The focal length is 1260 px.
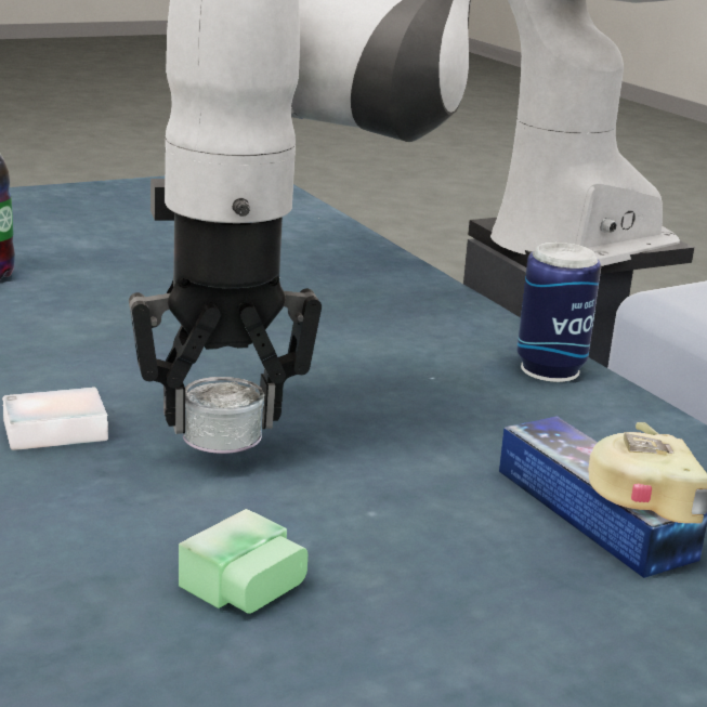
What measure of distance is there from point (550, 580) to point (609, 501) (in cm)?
7.1

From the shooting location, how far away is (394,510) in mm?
895

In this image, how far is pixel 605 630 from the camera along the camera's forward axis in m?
0.77

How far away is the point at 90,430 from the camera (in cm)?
95.9

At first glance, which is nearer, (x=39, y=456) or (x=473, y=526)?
(x=473, y=526)

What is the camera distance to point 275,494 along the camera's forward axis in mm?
907

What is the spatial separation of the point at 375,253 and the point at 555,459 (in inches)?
22.71

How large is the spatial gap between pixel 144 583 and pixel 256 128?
30.1 centimetres

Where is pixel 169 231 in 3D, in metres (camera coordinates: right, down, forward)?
(-0.214, -0.142, 1.465)

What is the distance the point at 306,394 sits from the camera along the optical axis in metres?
1.07

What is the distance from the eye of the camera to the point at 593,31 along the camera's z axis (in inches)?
54.10

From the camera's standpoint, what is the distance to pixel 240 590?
2.475 ft

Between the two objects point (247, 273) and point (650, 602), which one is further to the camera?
point (247, 273)

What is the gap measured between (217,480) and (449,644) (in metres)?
0.25

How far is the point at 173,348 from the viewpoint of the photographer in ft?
3.00

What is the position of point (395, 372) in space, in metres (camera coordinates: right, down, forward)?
(0.038, 0.017, 1.122)

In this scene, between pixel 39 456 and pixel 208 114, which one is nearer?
pixel 208 114

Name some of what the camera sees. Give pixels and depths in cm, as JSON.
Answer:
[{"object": "dark blue long box", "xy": [529, 447], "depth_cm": 92.0}, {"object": "round container", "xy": [221, 442], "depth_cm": 91.0}, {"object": "yellow tape measure", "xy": [657, 462], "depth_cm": 82.9}, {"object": "white small box", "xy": [64, 421], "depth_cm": 94.9}, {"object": "blue can", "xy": [553, 327], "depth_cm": 109.9}]
